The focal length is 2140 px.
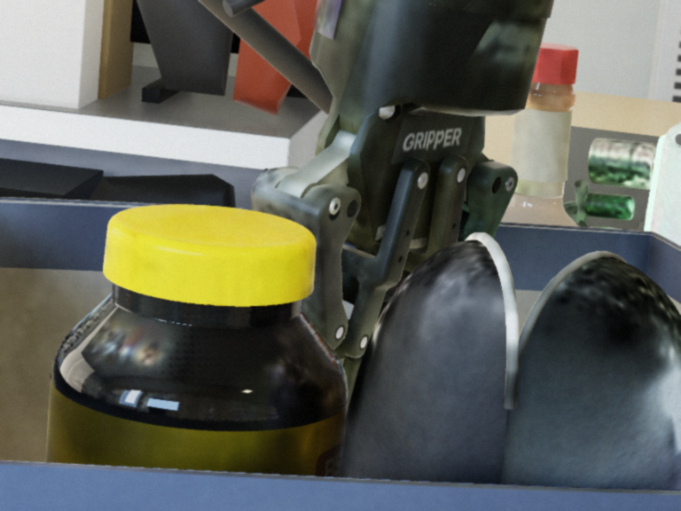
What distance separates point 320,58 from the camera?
0.693 meters

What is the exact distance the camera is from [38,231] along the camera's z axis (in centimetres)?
79.4

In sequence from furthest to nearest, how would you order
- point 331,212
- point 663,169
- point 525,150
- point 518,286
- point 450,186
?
point 663,169 → point 525,150 → point 518,286 → point 450,186 → point 331,212

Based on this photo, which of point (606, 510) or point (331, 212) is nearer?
point (606, 510)

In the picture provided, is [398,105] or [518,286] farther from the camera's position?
[518,286]

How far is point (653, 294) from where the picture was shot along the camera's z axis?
0.532 m

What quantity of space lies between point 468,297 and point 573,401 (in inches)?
1.41

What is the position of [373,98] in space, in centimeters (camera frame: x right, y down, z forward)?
(1.1, -5.0, 67.7)

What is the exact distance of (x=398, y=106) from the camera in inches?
26.91

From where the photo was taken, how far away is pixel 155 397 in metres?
0.539

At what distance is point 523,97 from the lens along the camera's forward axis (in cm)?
69.6

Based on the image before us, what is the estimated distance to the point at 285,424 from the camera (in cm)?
54.6

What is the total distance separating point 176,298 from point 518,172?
0.388 meters

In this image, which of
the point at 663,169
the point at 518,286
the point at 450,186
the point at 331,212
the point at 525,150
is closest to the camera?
the point at 331,212

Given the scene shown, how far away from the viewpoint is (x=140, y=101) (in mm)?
2689

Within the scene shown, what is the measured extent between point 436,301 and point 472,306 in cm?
1.2

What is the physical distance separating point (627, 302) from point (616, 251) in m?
0.315

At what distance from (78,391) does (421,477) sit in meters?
0.092

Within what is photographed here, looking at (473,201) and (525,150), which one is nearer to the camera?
(473,201)

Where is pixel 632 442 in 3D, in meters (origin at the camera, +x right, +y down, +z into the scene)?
(0.072, 0.046, 0.524)

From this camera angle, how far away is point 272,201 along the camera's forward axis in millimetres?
665

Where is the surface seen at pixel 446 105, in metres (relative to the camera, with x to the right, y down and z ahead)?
(0.034, -0.048, 0.676)

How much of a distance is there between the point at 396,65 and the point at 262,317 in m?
0.148
